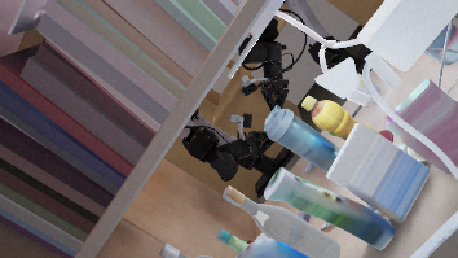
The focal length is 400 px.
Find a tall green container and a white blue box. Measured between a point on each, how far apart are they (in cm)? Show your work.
Tall green container: pixel (379, 227), depth ≈ 73.4 cm
White blue box: pixel (387, 186), depth ≈ 73.5 cm
Gap in the image plane ≈ 7.7 cm
Depth gap = 73.5 - 73.4 = 0.1 cm
Distance = √(gap in the image plane² + depth gap²) = √(7.7² + 0.1²) = 7.7 cm
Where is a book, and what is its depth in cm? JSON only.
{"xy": [1, 68], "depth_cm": 64.4}
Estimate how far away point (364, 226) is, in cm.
72.9
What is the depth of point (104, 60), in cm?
63.1
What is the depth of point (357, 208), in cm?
72.7
